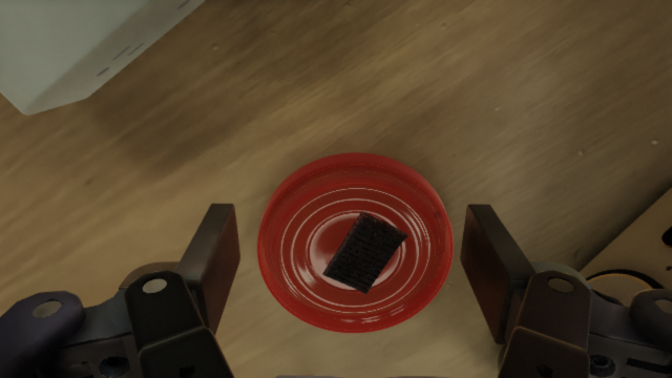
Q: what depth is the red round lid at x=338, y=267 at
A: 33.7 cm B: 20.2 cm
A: B
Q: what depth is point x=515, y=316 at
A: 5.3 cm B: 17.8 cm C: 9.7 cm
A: C
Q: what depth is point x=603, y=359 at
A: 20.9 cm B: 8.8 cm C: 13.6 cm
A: B
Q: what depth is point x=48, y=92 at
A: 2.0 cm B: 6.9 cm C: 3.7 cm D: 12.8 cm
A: D
